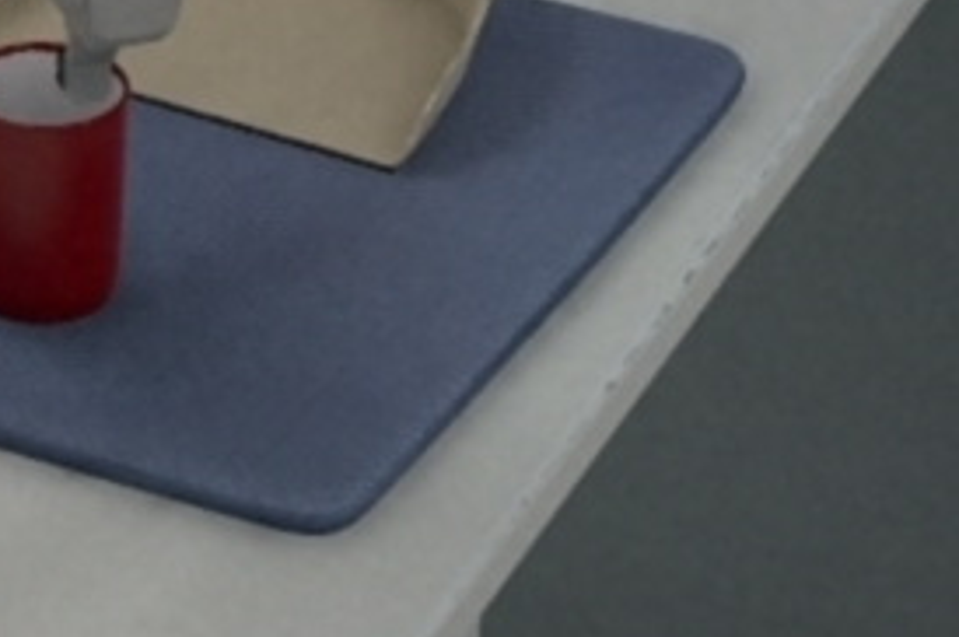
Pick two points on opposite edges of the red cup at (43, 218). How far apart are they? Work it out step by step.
Real size ≈ 11.5 cm
Edge pixels: (43, 42), (43, 325)
Apparent size = 325 − 42 = 283 px
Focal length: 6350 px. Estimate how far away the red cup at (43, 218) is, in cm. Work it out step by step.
Depth = focal length × real size / apparent size = 6350 × 11.5 / 283 = 258.0 cm
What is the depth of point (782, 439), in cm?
387.2
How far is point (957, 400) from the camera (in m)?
3.917
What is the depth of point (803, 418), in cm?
389.4
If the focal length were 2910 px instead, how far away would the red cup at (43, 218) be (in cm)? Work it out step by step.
Depth = focal length × real size / apparent size = 2910 × 11.5 / 283 = 118.3 cm
